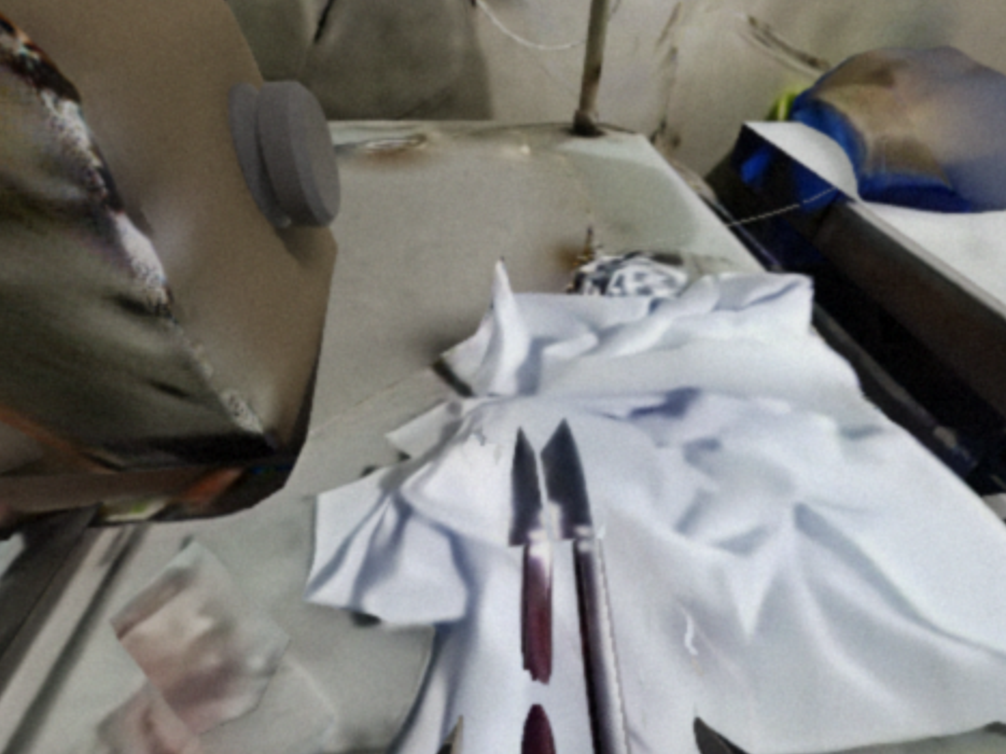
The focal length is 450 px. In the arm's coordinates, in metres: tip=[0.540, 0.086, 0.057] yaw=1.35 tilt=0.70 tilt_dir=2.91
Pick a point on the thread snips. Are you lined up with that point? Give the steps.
Thread snips: at (559, 459)
Going straight down, the gripper lands at: (570, 739)
Error right in the picture ≈ 0.003 m
Error up in the picture ≈ 0.069 m
Picture right, in the arm's axes = (cos(yaw), sin(yaw)) = (cos(1.35), sin(1.35)) = (0.219, 0.976)
Picture up, in the arm's axes = (-sin(yaw), cos(yaw)) = (-0.976, 0.219)
Move = error right × picture right + error up × picture up = 0.003 × (0.219, 0.976) + 0.069 × (-0.976, 0.219) = (-0.067, 0.018) m
New position = tip + move = (0.540, 0.086) + (-0.067, 0.018) = (0.473, 0.104) m
Length of the move = √((-0.067)² + 0.018²) = 0.069 m
Lined up (within 0.02 m)? 0.069 ≥ 0.02, so no
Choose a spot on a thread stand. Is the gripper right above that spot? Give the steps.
Thread stand: at (593, 48)
Going straight down, the gripper lands at: (570, 739)
Error right in the picture ≈ 0.057 m
Error up in the picture ≈ 0.434 m
Picture right, in the arm's axes = (cos(yaw), sin(yaw)) = (cos(1.35), sin(1.35)) = (0.219, 0.976)
Picture up, in the arm's axes = (-sin(yaw), cos(yaw)) = (-0.976, 0.219)
Move = error right × picture right + error up × picture up = 0.057 × (0.219, 0.976) + 0.434 × (-0.976, 0.219) = (-0.411, 0.151) m
New position = tip + move = (0.540, 0.086) + (-0.411, 0.151) = (0.129, 0.237) m
Length of the move = √((-0.411)² + 0.151²) = 0.438 m
Lined up (within 0.02 m)? 0.438 ≥ 0.02, so no
